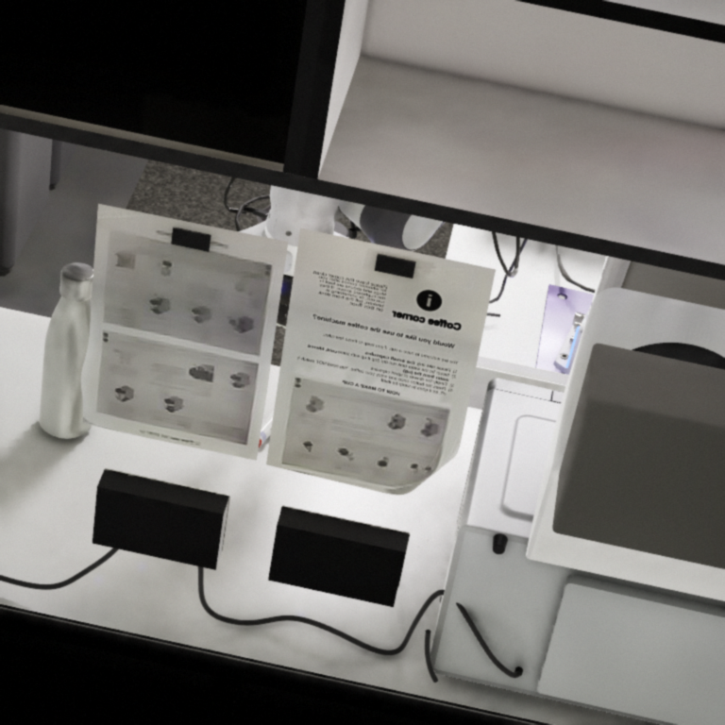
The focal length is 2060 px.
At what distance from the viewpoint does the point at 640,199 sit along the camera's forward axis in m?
2.098

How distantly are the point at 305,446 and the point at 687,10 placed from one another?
2.147 feet

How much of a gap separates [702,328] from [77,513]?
0.852 meters

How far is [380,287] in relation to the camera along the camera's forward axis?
210.4cm

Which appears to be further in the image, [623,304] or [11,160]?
[11,160]

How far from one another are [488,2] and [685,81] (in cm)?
22.9

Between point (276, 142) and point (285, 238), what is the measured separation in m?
0.548

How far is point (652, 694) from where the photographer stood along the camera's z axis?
2388 millimetres

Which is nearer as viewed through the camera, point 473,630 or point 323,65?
point 323,65

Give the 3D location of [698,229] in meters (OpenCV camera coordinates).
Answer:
(0.337, -0.133, 2.068)

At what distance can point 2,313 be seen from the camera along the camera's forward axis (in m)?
2.914

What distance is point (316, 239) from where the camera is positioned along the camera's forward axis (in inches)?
81.95

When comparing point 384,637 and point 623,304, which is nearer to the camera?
point 623,304

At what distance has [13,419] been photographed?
8.972 ft

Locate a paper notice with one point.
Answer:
(359, 370)

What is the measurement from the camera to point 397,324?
2127 mm

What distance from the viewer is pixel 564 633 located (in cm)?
235.7

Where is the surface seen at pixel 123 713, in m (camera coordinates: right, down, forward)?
(-0.295, 0.432, 2.534)
